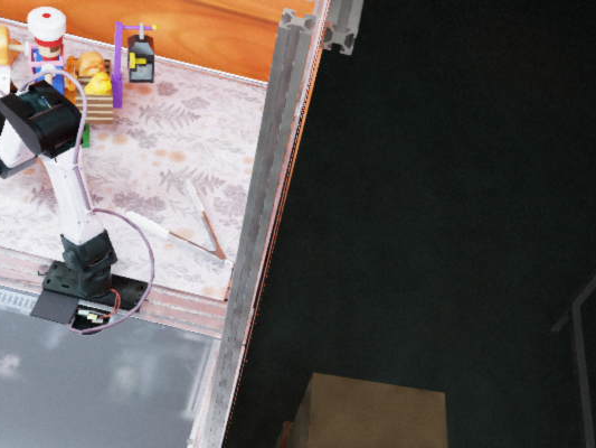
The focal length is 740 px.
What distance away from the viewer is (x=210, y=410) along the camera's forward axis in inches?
46.83

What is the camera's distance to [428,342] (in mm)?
2508

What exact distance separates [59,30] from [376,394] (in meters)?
0.991

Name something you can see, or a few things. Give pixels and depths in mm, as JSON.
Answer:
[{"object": "pole", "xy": [116, 62], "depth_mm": 1654}, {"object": "toy", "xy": [50, 25], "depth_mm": 1520}, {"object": "lantern", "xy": [135, 47], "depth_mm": 1620}, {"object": "yellow fake bread", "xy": [104, 86], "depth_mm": 1636}]

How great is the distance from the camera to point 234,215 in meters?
1.715

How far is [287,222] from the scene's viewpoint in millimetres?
2741

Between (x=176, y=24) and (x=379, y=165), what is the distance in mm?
1275

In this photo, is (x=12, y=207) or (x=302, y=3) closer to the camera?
(x=12, y=207)

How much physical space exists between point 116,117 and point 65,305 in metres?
0.568

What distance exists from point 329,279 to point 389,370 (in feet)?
1.284

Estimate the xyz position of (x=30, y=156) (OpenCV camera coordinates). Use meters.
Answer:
(-0.520, -0.132, 1.444)

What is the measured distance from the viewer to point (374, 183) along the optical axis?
2.954 m

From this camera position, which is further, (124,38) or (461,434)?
(461,434)

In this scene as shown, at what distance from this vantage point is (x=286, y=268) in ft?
8.541

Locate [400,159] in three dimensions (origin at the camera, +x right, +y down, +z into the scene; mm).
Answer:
(429, -268, 3072)

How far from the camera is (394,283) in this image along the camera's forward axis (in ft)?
8.672

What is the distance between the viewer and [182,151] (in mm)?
1817

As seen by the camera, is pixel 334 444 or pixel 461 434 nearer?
pixel 334 444
